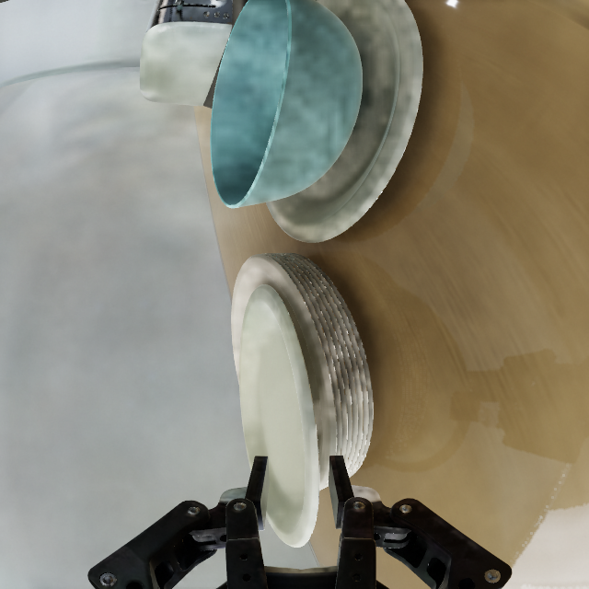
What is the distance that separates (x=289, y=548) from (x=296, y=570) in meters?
0.426

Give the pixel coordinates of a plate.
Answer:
[290, 409]

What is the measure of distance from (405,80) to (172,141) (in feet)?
3.055

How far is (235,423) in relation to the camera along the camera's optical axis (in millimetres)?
438

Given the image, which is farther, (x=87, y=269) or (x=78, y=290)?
(x=87, y=269)

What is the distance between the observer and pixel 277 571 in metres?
0.063

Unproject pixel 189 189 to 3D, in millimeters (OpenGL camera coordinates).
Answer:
(-283, 283, -702)

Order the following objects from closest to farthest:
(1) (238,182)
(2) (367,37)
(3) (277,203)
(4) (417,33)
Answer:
(4) (417,33), (2) (367,37), (1) (238,182), (3) (277,203)

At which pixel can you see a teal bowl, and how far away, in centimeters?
(283, 140), 12.3 centimeters

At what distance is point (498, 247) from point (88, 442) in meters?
0.537

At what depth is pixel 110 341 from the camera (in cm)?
43.3

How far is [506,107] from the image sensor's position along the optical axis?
0.082 meters

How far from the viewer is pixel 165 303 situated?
51.2 cm

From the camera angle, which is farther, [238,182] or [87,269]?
[87,269]

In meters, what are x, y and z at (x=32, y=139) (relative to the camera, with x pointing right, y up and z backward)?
(-0.936, 0.554, -0.612)

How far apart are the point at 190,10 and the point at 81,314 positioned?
57.8cm

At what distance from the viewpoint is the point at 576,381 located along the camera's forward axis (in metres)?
0.070

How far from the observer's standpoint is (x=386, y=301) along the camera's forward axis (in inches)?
6.74

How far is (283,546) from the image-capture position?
1.117 ft
